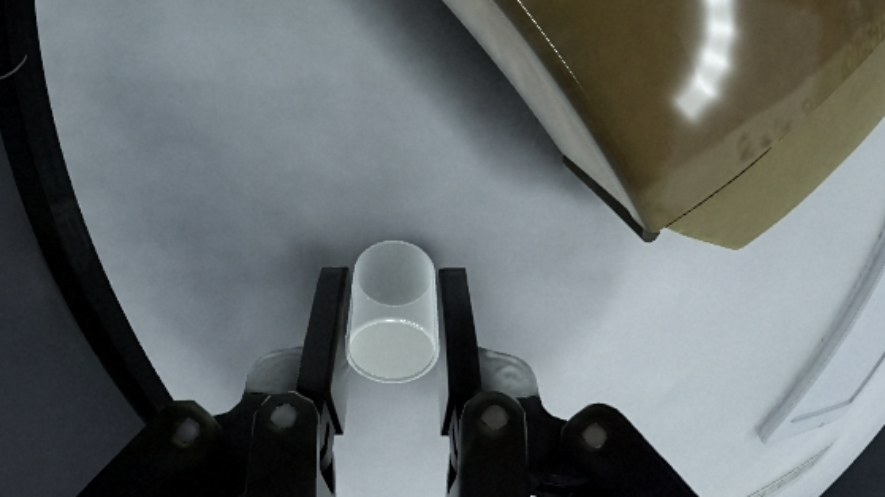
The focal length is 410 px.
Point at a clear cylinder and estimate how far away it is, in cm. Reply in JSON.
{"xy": [404, 342], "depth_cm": 8.8}
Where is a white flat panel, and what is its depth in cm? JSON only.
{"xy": [808, 396], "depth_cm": 15.5}
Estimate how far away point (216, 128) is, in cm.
10.2
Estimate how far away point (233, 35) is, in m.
0.092
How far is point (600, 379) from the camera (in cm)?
14.3
